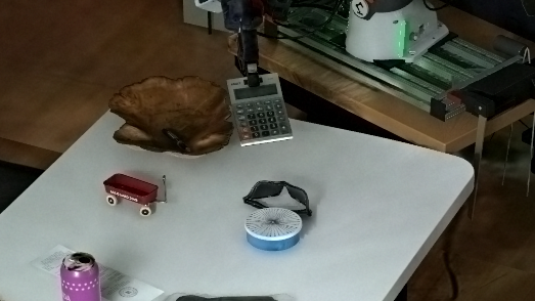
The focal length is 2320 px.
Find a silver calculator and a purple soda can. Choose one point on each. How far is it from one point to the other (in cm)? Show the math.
Silver calculator: at (266, 108), depth: about 433.6 cm
Purple soda can: at (77, 283), depth: about 389.2 cm
Gap across the image: about 45.8 cm
Depth gap = 433.6 - 389.2 = 44.4 cm
Distance = sqrt(gap across the image^2 + depth gap^2) = sqrt(45.8^2 + 44.4^2) = 63.8 cm
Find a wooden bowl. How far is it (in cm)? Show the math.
Position in the image: (201, 117)
Edge pixels: (120, 117), (230, 117)
Apparent span = 230 - 120 = 110 px
True span: about 21.1 cm
Distance from the camera = focal length * true span / apparent span = 2320 * 21.1 / 110 = 445.0 cm
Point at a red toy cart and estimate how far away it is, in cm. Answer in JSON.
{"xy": [129, 185], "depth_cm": 430.3}
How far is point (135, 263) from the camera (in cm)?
413.0
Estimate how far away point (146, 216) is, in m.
4.262
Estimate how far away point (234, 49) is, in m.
4.794
